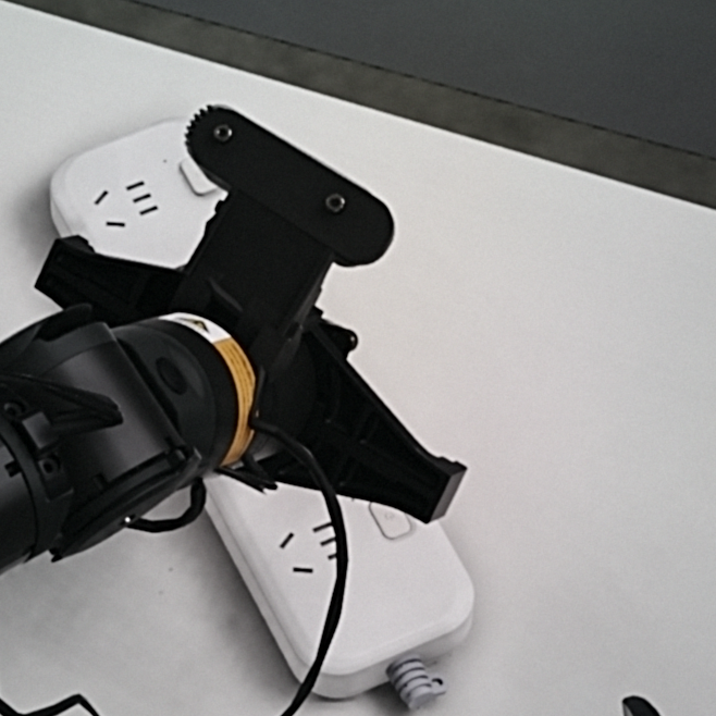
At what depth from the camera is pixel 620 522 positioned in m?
1.440

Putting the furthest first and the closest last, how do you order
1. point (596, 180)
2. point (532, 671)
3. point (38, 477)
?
1. point (596, 180)
2. point (532, 671)
3. point (38, 477)

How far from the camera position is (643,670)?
4.617 ft

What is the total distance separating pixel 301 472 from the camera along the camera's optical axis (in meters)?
1.317

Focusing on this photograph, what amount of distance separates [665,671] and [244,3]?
3.659 ft

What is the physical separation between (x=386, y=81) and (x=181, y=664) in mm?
1104

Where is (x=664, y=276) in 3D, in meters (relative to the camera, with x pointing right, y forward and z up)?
(0.121, 1.498, 0.032)

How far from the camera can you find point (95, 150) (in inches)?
58.58

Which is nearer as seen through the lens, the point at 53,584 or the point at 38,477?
the point at 38,477

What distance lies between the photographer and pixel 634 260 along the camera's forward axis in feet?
4.927

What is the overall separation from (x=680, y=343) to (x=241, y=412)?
0.293 m

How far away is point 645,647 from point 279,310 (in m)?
0.236

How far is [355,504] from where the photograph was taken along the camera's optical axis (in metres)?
1.409

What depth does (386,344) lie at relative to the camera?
147.8 centimetres

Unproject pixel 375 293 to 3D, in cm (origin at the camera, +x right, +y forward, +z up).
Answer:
(0.7, 149.0, 2.5)

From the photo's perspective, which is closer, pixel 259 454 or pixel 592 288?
pixel 259 454

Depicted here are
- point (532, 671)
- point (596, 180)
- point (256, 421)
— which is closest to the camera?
point (256, 421)

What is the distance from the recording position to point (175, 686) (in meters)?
1.398

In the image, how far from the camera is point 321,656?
4.095 feet

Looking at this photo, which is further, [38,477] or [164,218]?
[164,218]

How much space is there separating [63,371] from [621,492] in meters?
0.348

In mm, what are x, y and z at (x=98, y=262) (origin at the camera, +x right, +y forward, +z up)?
(-91, 1333, 33)

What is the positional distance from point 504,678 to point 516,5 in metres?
1.020
